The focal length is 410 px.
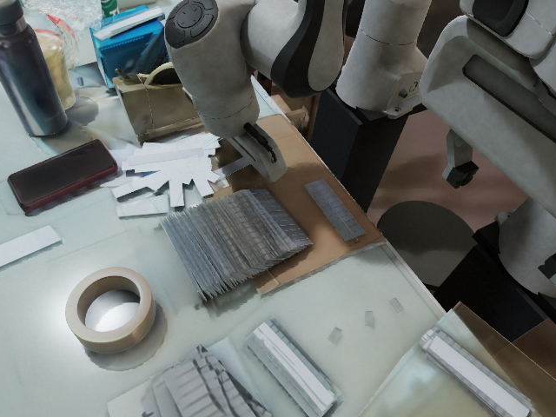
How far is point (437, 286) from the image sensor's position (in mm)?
1006

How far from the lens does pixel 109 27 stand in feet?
2.59

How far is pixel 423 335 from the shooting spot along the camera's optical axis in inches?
21.14

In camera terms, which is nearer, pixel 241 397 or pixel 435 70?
pixel 435 70

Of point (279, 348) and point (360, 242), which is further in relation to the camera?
point (360, 242)

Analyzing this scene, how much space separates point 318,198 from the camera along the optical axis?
68.3 centimetres

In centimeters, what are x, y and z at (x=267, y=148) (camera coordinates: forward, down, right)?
(57.3, -8.5, -1.5)

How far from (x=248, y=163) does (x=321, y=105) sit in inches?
11.76

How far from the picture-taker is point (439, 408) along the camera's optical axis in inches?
19.12

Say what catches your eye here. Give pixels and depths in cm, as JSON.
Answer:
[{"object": "brown mat", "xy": [288, 195], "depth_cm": 68.5}, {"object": "white strip", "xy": [223, 174], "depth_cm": 69.7}, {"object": "dark flask", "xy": [38, 111], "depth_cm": 67.6}]

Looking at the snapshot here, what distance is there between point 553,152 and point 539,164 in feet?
0.04

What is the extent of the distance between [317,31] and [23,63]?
0.46 meters

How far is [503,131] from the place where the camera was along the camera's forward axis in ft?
0.82

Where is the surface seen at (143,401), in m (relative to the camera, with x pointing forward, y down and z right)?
(0.467, 0.222, -0.154)

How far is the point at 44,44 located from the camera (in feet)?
2.27

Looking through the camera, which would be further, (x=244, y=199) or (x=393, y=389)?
(x=244, y=199)

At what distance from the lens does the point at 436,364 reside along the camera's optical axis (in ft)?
1.70

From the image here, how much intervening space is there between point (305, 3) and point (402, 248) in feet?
2.50
